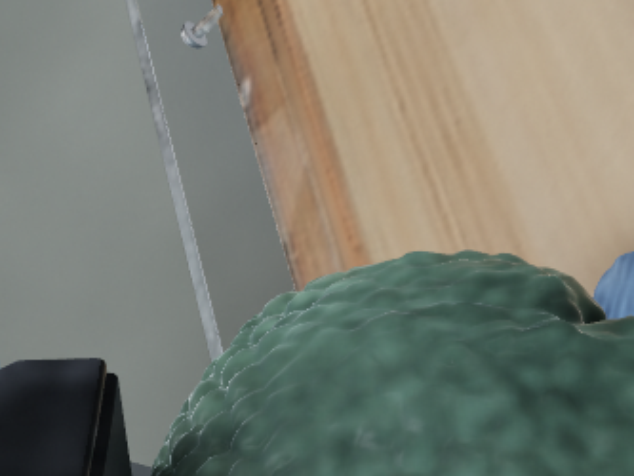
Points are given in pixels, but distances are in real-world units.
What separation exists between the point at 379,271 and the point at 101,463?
0.086 ft

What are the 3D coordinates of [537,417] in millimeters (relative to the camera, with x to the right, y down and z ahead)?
(13, 11, 80)

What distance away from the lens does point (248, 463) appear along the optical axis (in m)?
0.086

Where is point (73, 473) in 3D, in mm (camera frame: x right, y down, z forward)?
(-14, 14, 80)

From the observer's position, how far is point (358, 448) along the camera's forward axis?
8.3 centimetres

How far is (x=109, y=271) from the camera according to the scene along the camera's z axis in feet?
3.874

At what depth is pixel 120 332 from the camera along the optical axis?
114.3cm

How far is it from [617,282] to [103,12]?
1.172 metres

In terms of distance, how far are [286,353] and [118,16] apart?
49.05 inches

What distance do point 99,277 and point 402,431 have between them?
3.685 feet

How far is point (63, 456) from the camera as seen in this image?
81 mm

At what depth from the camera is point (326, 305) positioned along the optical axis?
0.310 ft

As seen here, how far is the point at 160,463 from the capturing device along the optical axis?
0.094 m

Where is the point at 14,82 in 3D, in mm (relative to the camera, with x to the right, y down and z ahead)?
(-312, -160, 1393)

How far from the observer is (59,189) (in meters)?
1.274

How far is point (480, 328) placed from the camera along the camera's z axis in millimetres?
86
